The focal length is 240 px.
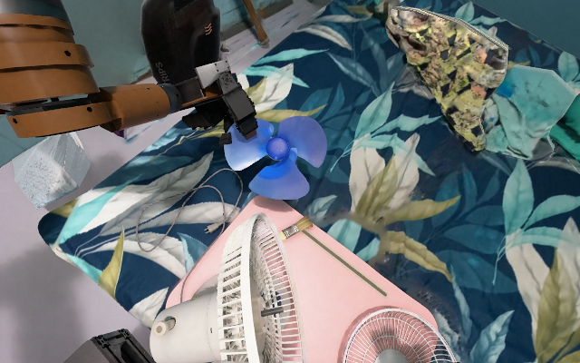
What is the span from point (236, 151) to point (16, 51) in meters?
0.33

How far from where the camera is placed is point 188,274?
58.3 centimetres

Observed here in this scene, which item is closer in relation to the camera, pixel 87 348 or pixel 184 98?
pixel 184 98

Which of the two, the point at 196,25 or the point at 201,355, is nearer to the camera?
the point at 201,355

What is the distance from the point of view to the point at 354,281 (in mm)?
633

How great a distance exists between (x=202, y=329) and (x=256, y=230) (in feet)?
0.52

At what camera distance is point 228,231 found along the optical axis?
0.64m

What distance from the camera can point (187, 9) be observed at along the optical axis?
859mm

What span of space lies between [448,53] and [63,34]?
112.7 cm

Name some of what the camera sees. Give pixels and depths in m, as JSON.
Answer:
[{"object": "grey power cord", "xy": [214, 226], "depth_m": 0.634}, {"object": "white angular block", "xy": [41, 166], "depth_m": 0.779}, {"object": "electric fan", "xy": [249, 312], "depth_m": 0.224}, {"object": "light turquoise cloth", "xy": [521, 104], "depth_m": 0.899}, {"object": "blue fan blade", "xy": [288, 179], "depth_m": 0.503}]

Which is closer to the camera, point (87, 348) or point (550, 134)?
point (87, 348)

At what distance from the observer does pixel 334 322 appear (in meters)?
0.59

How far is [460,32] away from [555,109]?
433mm

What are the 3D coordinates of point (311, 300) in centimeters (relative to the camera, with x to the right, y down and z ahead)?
(5.3, 29.5, 60.0)

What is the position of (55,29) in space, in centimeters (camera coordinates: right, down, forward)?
(-20.7, -13.4, 21.5)

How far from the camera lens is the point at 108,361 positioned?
410 mm

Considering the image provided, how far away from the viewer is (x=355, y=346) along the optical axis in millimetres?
573

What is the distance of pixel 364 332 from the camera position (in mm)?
587
